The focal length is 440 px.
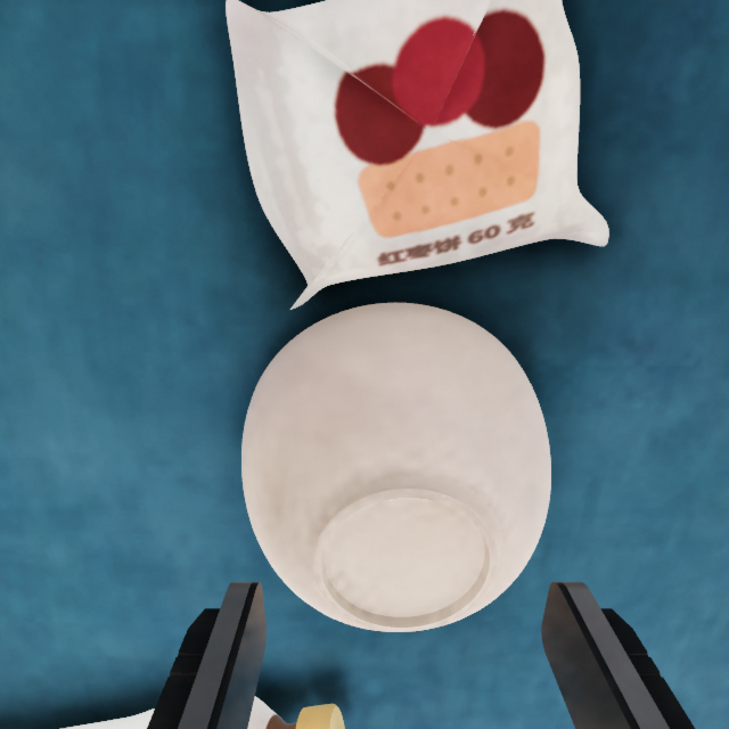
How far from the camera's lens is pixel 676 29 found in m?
0.132

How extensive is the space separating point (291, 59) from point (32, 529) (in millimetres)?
216

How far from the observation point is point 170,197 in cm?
14.8

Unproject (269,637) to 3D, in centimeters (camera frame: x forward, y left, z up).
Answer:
(22.2, 4.8, -13.7)

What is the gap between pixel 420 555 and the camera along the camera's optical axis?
0.413 ft

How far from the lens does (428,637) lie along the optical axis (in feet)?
0.731

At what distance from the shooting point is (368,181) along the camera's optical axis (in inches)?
4.78

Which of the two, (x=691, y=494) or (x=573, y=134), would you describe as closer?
(x=573, y=134)

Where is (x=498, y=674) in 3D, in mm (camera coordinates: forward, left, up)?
(233, -71, -164)

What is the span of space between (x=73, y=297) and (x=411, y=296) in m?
0.123

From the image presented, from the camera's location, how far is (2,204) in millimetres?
148

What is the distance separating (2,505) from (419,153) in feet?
0.727

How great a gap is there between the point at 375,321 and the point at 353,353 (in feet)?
0.057

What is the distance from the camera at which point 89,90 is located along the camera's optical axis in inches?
5.37

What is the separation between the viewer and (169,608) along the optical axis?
0.704ft

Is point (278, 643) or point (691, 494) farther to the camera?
point (278, 643)
